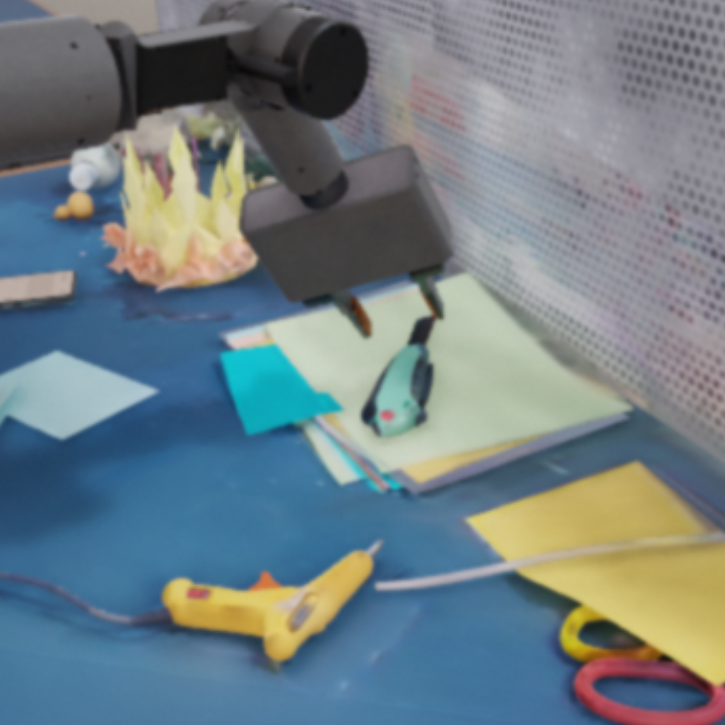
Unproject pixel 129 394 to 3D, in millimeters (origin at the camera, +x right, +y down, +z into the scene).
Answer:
(-202, 27, 1105)

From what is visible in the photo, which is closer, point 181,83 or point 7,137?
point 7,137

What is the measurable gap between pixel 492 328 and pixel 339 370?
0.491 feet

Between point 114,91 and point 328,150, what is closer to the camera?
point 114,91

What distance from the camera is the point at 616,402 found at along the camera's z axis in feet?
3.31

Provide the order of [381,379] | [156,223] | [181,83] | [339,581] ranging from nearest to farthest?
[181,83], [339,581], [381,379], [156,223]

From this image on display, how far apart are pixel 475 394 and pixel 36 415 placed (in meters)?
0.37

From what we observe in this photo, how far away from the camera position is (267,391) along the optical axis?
3.555ft

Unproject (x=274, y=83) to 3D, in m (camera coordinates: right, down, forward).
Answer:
(-0.053, -0.167, 0.766)

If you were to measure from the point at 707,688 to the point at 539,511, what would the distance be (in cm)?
21.0

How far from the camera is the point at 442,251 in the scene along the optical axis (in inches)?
37.28

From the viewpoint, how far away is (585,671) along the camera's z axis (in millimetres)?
726

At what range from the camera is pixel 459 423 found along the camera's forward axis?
3.282ft

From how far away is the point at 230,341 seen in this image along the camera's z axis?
1.18 m

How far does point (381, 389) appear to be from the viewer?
102.3cm

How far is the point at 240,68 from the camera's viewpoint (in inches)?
30.01

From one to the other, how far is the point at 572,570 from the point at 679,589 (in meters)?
0.07
